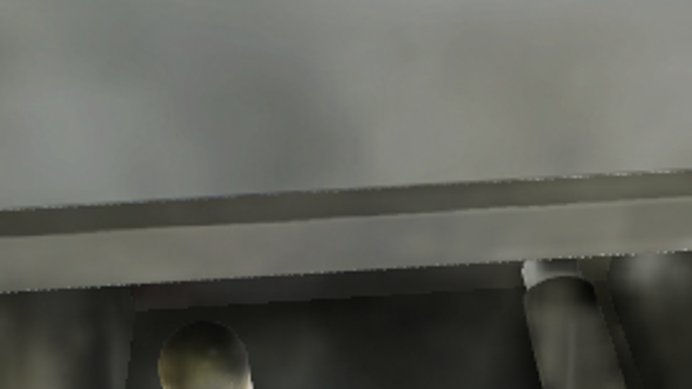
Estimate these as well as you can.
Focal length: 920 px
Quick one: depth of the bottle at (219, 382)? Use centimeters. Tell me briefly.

The distance from the camera to the bottle at (219, 382) is 34 centimeters.

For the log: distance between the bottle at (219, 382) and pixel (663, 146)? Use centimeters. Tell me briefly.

The real-world distance between the bottle at (219, 382) and pixel (663, 146) is approximately 24 centimeters.

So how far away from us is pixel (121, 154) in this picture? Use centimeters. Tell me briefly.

The range from the camera to pixel (121, 154) is 12 centimeters.

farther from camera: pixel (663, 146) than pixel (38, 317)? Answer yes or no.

no

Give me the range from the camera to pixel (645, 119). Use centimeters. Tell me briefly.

The range from the camera to pixel (645, 119) is 12 centimeters.

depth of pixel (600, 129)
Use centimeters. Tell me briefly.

In this image, the depth of pixel (600, 129) is roughly 12 centimeters.

